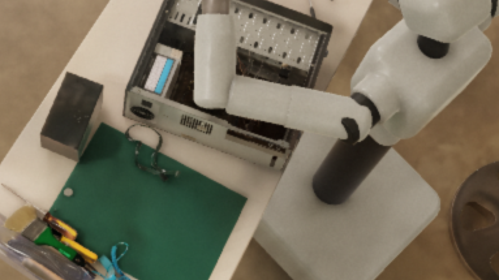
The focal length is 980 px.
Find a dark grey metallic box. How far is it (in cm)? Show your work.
Pixel: (80, 111)
Opposite edges: (56, 153), (87, 79)
Size in the image = √((87 − 56)² + (153 − 79)²) = 80 px
True size ≈ 19.0 cm
Distance = focal length × true size / size in the image = 980 × 19.0 / 80 = 232.8 cm
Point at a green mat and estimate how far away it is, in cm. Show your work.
Pixel: (145, 216)
Opposite edges: (70, 174), (221, 253)
Size in the image = √((221 − 70)² + (253 − 174)²) = 170 px
True size ≈ 40.7 cm
Distance = focal length × true size / size in the image = 980 × 40.7 / 170 = 234.6 cm
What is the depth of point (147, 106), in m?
2.324
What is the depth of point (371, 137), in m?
2.467
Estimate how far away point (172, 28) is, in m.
2.534
